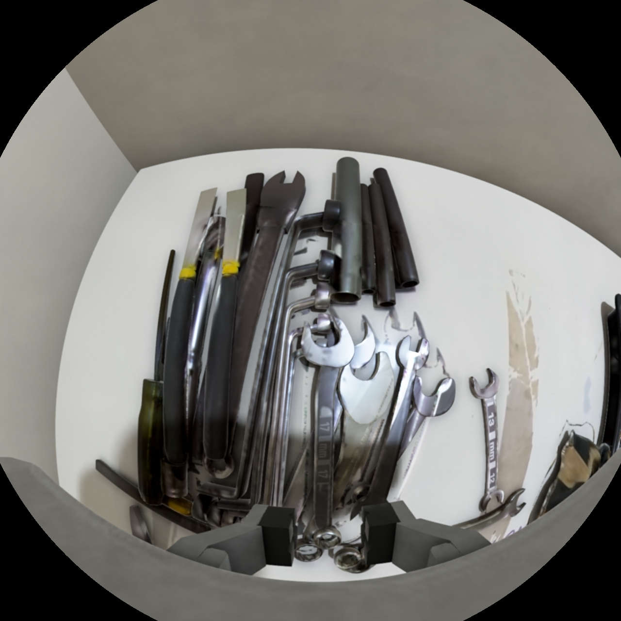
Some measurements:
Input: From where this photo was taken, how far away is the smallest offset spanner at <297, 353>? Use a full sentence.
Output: From the look of it, the smallest offset spanner at <297, 353> is 176 millimetres from the camera.
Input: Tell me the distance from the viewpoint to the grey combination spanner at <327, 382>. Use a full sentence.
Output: The estimated depth of the grey combination spanner at <327, 382> from the camera is 162 millimetres.
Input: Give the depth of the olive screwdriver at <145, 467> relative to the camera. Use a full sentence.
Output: The distance from the camera to the olive screwdriver at <145, 467> is 135 millimetres.
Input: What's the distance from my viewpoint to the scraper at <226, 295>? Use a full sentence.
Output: The range from the camera to the scraper at <226, 295> is 175 millimetres.
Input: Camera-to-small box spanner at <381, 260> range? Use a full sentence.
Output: The depth of the small box spanner at <381, 260> is 190 millimetres.
